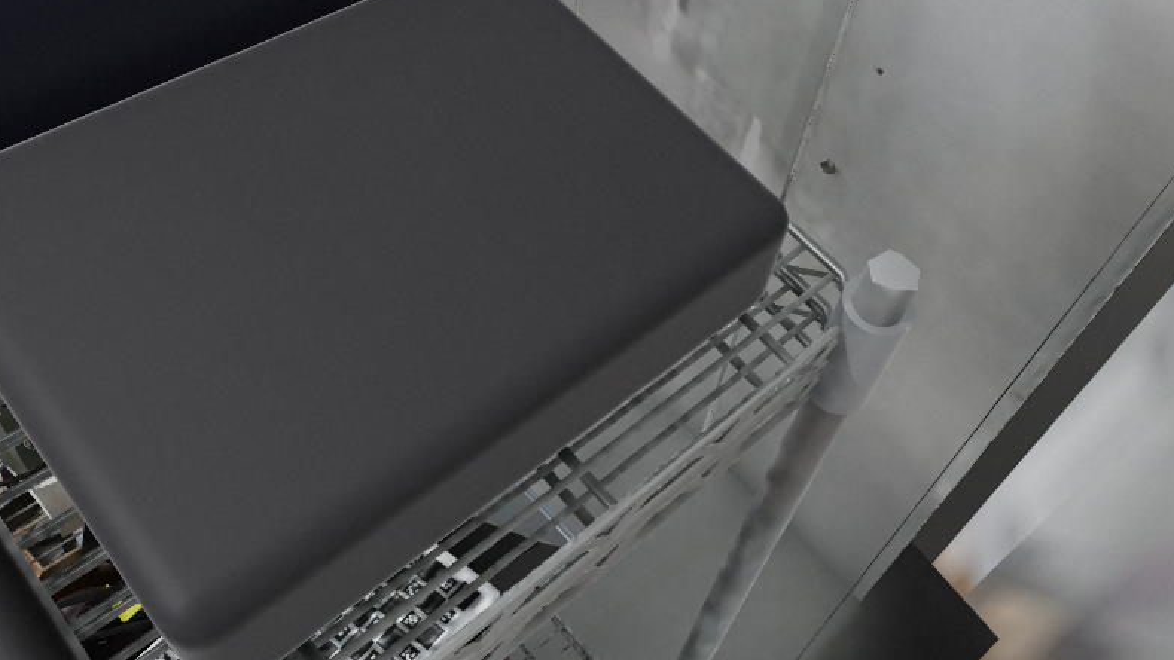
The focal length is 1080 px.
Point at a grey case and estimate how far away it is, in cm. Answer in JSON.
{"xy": [539, 254], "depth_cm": 39.8}
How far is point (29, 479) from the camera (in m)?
0.38
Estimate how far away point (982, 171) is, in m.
1.26
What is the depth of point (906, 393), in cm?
159.2
